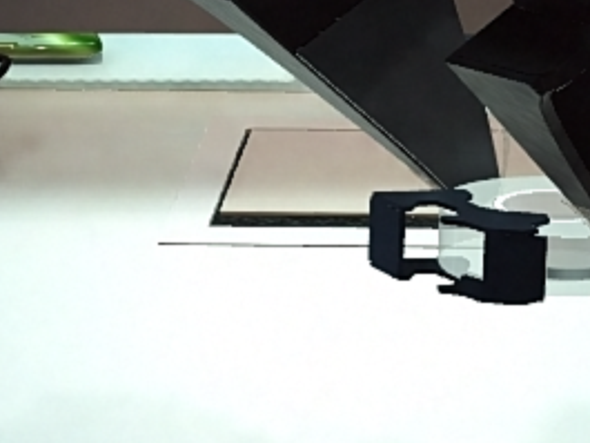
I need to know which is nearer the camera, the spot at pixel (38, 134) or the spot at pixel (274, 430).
spot at pixel (274, 430)
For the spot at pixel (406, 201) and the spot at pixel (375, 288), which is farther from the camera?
spot at pixel (375, 288)
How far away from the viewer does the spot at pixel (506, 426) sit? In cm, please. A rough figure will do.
101
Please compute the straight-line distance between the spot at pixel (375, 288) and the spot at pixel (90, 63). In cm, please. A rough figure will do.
24
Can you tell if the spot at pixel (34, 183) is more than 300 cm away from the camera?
no
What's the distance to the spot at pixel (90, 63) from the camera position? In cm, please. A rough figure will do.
132
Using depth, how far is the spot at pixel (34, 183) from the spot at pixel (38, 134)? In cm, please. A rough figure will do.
5
